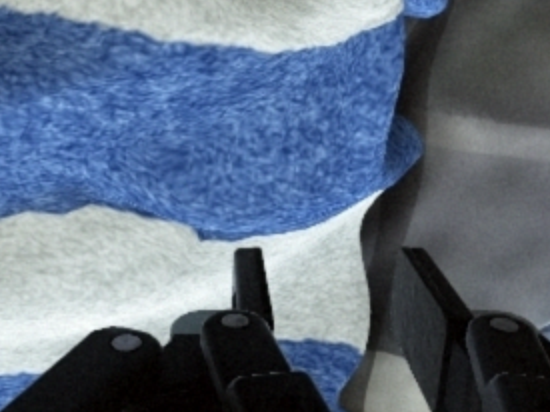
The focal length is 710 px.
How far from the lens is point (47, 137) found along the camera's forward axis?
169 millimetres

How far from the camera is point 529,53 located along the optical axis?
0.658 ft

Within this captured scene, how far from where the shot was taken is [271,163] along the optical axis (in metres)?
0.186

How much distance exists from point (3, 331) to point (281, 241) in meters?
0.077

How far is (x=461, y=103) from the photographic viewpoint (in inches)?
8.04

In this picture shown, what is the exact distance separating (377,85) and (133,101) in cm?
6.2

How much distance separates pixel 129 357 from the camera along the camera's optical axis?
11.3cm

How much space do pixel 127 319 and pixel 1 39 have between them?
8.1cm

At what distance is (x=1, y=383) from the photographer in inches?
7.54

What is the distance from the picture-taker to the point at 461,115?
20.4cm

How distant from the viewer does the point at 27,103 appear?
0.164 metres

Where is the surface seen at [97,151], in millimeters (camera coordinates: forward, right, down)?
(174, -44, -14)

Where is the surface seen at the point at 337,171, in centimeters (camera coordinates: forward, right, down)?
(19.2, 1.6, -1.0)

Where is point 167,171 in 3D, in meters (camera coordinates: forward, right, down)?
(0.180, -0.028, -0.009)

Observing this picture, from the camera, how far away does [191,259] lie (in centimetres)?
19.1
